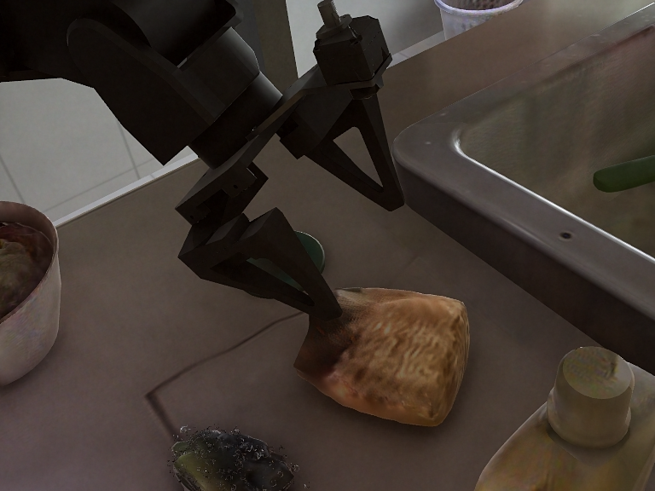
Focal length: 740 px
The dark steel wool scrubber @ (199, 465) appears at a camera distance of 40 cm.
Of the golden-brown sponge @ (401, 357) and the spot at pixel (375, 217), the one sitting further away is the spot at pixel (375, 217).
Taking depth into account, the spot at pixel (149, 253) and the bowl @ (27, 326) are 14 cm apart.
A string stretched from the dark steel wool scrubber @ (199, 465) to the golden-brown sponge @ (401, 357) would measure 13 cm.
